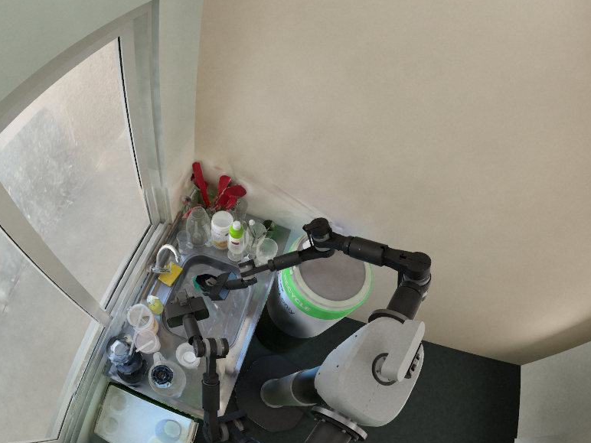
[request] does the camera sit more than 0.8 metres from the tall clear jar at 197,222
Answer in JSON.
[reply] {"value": true}
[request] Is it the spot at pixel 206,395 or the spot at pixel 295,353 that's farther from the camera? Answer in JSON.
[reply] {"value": "spot at pixel 295,353"}
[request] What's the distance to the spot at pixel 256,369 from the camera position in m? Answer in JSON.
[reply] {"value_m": 2.0}
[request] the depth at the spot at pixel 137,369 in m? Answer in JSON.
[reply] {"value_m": 1.0}
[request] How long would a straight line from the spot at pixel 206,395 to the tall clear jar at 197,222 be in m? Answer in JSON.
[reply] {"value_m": 0.8}
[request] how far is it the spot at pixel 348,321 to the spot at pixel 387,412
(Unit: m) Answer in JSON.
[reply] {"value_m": 1.8}
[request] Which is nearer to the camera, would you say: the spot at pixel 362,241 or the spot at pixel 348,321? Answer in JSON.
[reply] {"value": "spot at pixel 362,241"}
